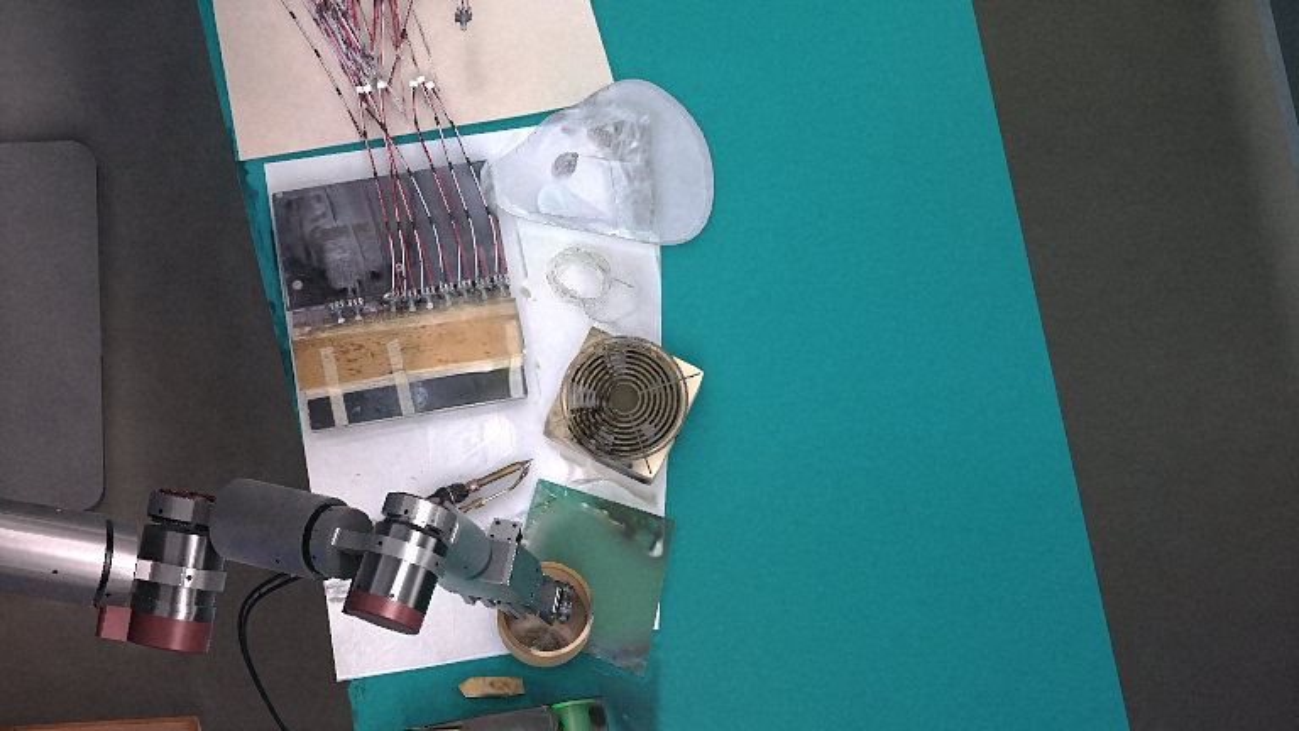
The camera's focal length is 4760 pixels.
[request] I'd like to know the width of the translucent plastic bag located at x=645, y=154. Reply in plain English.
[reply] My estimate is 18cm.
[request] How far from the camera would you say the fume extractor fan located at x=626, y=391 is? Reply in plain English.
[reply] Maybe 447cm.
